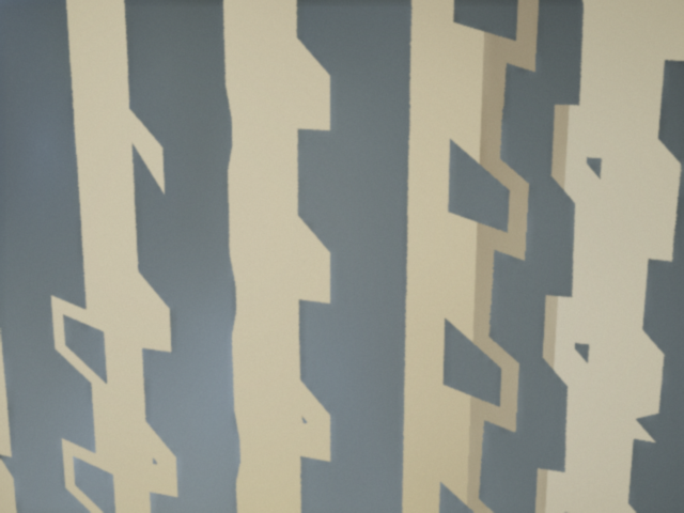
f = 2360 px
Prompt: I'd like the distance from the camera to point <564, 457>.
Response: ~110.4cm

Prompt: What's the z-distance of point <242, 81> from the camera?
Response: ~116.1cm

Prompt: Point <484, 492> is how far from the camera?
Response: ~114.7cm

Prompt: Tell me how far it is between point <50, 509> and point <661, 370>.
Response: ~44.5cm

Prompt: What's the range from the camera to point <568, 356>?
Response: ~110.7cm

